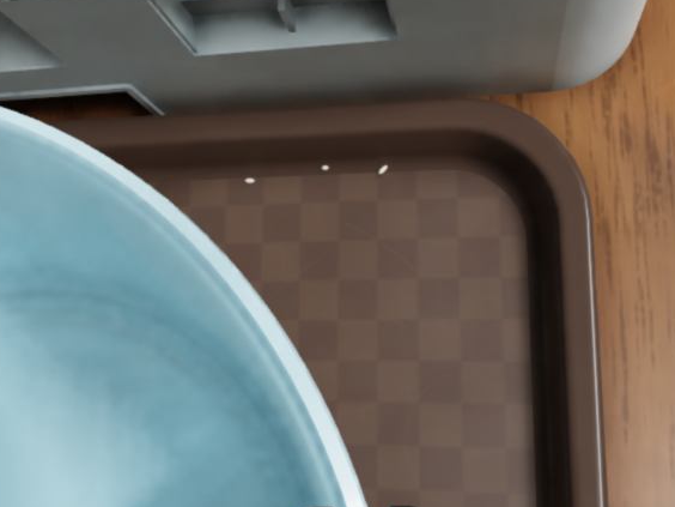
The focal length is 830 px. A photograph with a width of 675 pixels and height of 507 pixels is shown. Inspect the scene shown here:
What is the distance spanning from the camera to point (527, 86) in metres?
0.275

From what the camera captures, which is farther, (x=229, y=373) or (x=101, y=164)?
(x=229, y=373)

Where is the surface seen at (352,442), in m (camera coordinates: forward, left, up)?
(0.266, -0.005, -0.060)

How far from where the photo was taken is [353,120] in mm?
268

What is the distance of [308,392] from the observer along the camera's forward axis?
71mm

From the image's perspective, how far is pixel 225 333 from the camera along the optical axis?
0.354ft

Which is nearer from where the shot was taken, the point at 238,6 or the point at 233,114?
the point at 238,6

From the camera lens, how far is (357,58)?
0.826 ft

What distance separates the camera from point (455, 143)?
26.9cm

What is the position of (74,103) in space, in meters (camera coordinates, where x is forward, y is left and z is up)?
(0.312, 0.099, 0.056)

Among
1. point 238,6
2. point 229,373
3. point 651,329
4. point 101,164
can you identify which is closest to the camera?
point 101,164

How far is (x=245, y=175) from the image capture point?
28.9 centimetres

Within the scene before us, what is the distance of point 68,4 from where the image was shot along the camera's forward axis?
0.217 meters

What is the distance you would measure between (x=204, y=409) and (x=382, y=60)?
15.9 centimetres

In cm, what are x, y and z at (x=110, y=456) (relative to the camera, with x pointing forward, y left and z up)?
(12.3, 3.3, -3.0)

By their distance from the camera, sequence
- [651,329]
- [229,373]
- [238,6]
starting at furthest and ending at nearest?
[651,329] → [238,6] → [229,373]

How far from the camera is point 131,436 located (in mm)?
123

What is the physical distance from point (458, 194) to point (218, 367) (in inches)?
6.61

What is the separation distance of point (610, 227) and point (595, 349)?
0.046 meters

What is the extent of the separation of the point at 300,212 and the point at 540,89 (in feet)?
0.295

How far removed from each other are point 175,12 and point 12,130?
16.2 centimetres

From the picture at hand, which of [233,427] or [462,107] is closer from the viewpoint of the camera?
[233,427]

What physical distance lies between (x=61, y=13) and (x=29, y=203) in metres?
0.139
